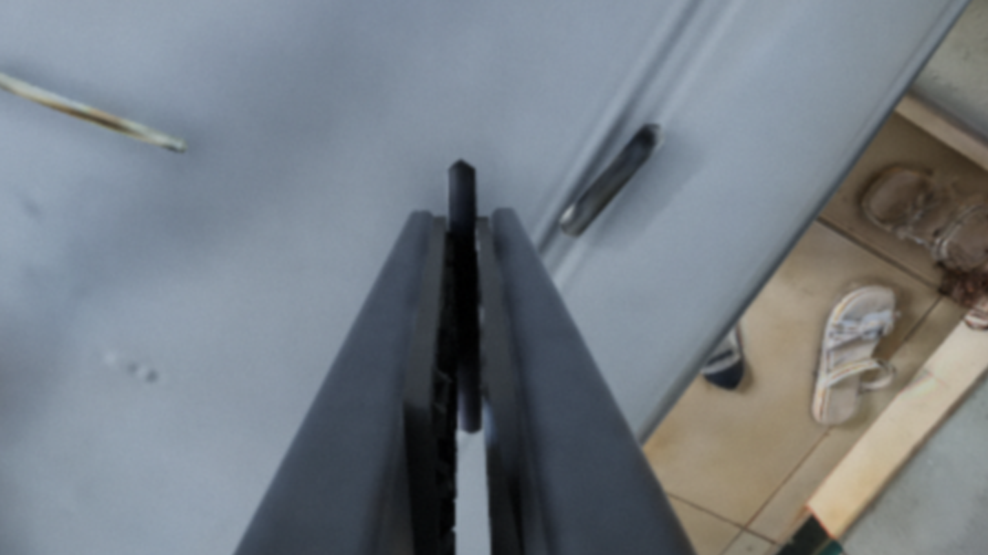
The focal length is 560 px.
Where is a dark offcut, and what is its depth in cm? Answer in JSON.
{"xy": [619, 177], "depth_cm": 11.6}
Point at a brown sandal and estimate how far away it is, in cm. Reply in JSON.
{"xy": [931, 222], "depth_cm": 83.7}
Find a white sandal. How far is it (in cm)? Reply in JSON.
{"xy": [845, 348], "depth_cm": 90.1}
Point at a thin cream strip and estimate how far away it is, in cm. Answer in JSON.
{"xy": [180, 142], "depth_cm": 11.3}
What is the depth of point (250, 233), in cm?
12.2
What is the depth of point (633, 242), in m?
0.124
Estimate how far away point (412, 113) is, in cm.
11.5
